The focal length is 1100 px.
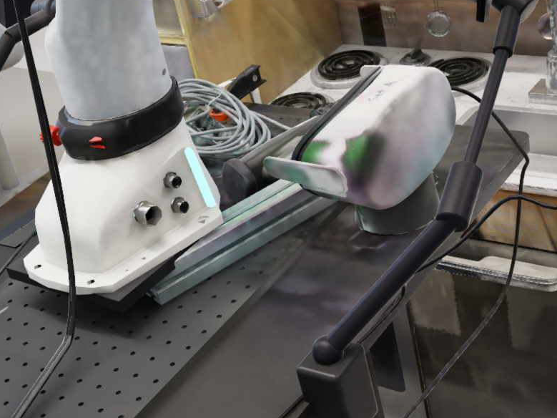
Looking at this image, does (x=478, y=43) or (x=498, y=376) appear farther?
(x=478, y=43)

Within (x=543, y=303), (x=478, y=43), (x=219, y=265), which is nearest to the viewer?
(x=219, y=265)

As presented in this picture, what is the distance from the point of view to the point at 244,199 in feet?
3.908

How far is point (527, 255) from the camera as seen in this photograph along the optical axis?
152.6cm

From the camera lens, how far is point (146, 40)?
107.3cm

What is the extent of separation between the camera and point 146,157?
3.621ft

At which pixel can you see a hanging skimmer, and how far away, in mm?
(435,27), 1809 mm

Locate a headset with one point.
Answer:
[358, 132]

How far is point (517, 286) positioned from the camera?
4.993ft

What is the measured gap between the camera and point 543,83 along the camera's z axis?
5.473 ft

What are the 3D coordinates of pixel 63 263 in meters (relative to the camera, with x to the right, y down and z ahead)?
(-0.215, 0.055, 1.112)

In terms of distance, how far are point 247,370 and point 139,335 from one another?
0.421ft

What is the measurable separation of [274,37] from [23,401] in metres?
0.977

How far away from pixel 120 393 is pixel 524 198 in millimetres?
407

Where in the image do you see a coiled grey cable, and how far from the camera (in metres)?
(233, 107), 1.420 metres

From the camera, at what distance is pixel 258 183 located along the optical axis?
4.138 ft

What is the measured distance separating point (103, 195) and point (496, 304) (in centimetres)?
48.4

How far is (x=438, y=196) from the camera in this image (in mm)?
1208

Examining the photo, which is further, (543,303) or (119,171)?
(543,303)

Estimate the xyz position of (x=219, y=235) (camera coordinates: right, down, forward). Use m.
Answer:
(-0.061, 0.028, 1.139)
